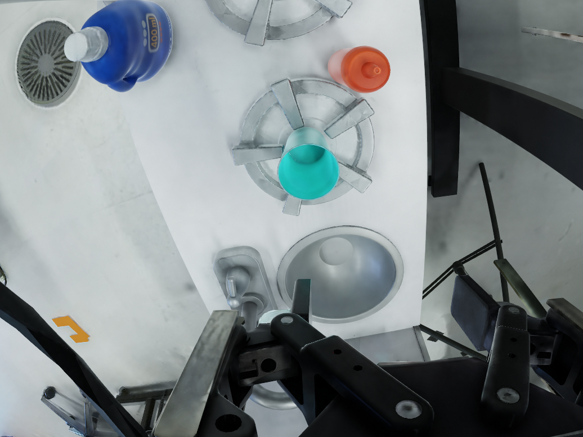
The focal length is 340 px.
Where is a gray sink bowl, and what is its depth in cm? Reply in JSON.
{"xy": [331, 258], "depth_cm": 49.2}
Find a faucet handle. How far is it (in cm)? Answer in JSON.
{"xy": [237, 275], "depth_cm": 37.6}
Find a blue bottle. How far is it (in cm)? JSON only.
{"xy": [140, 44], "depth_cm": 18.9}
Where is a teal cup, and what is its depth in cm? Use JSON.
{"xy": [300, 158], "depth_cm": 31.8}
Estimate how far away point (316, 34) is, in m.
0.26
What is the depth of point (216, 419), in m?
0.07
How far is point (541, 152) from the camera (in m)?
0.38
